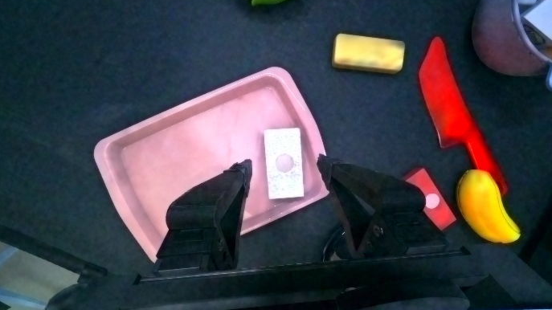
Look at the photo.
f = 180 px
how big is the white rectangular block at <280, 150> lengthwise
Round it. In real life, the white rectangular block at <280, 150> is about 0.07 meters long.
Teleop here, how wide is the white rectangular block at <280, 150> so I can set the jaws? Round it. The width of the white rectangular block at <280, 150> is 0.04 meters.
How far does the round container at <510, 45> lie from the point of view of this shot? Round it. The camera's distance to the round container at <510, 45> comes out to 0.16 meters.
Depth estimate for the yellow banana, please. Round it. The photo places the yellow banana at a depth of 0.19 meters.
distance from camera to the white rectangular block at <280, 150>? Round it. The camera sees the white rectangular block at <280, 150> at a depth of 0.18 meters.
